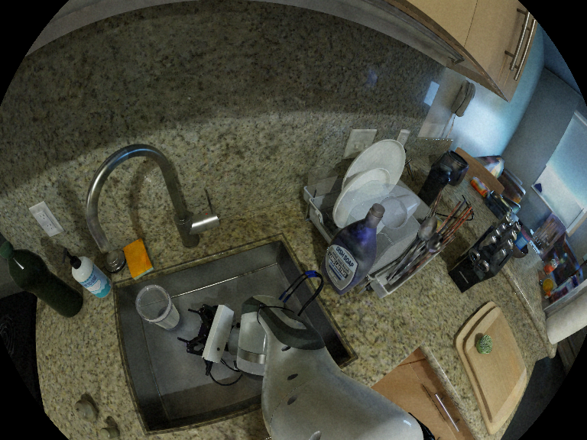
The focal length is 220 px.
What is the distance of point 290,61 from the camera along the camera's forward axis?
38.5cm

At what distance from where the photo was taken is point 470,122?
3.294ft

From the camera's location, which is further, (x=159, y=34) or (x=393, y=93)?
(x=393, y=93)

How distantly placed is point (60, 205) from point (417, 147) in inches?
52.66

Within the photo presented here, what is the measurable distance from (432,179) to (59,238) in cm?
126.5

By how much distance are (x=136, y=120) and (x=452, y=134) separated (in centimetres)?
148.1

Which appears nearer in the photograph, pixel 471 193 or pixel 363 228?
pixel 363 228

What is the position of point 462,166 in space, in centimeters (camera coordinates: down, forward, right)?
(-24.5, 75.6, 77.0)

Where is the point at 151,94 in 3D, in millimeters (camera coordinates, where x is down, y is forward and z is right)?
(-240, 302, -270)

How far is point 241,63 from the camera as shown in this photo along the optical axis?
1.131ft

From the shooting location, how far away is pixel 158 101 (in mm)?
321

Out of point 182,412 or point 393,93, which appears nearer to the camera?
point 182,412

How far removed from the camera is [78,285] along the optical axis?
39.6cm

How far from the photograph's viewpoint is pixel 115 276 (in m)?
0.453

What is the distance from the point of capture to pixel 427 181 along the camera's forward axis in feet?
2.393

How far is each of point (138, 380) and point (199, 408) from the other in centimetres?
18.3

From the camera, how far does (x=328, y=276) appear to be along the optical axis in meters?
0.534
